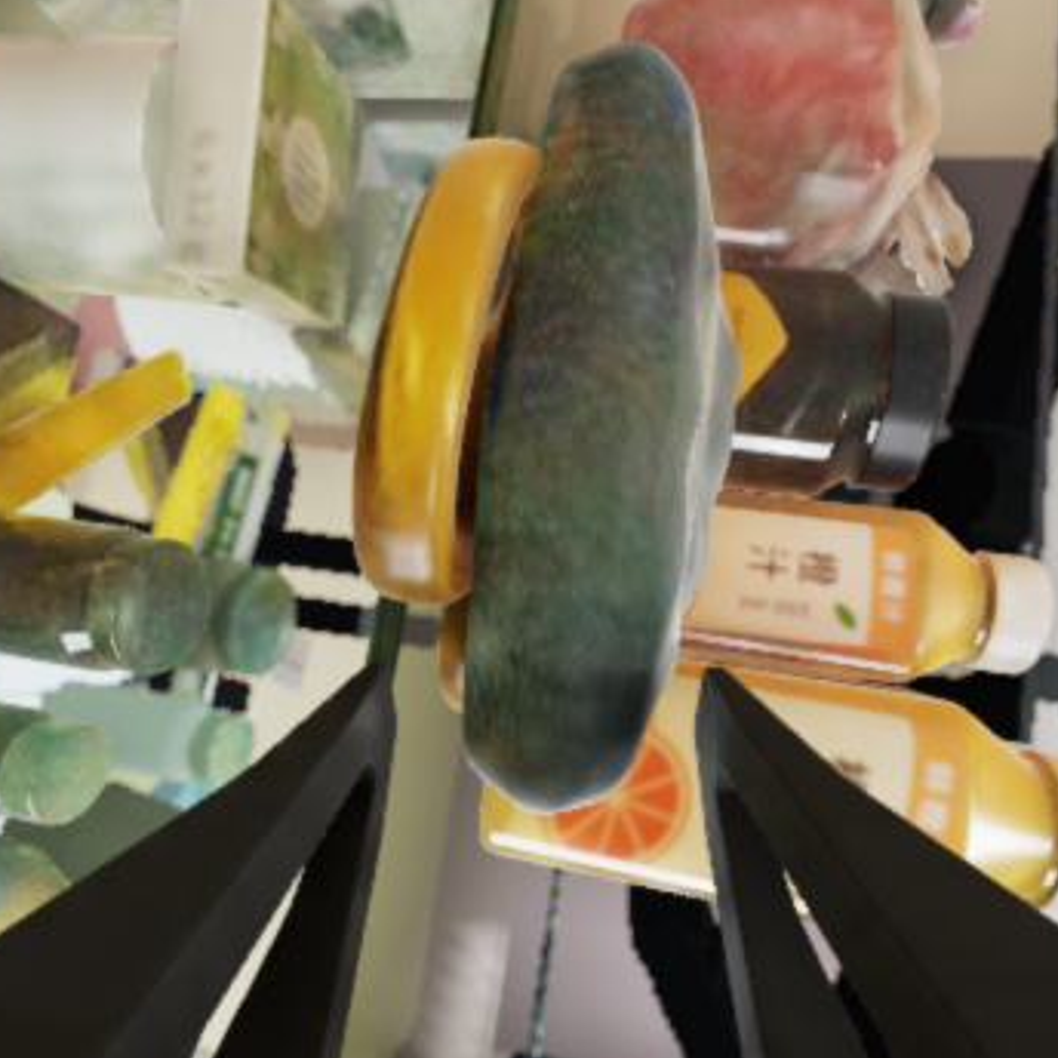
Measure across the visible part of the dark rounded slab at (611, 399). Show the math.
Actual size ≈ 13.1 cm
Opposite edges: (553, 811), (661, 52)
Apparent size = sqrt((661 - 553)^2 + (811 - 52)^2) = 767 px
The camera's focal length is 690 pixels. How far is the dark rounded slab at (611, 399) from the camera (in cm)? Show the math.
Distance = focal length * actual size / apparent size = 690 * 13.1 / 767 = 11.8 cm
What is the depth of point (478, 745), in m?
0.104
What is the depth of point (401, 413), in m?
0.088
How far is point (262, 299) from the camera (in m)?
0.284
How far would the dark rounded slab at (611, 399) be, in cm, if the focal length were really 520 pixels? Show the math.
Distance = focal length * actual size / apparent size = 520 * 13.1 / 767 = 8.9 cm
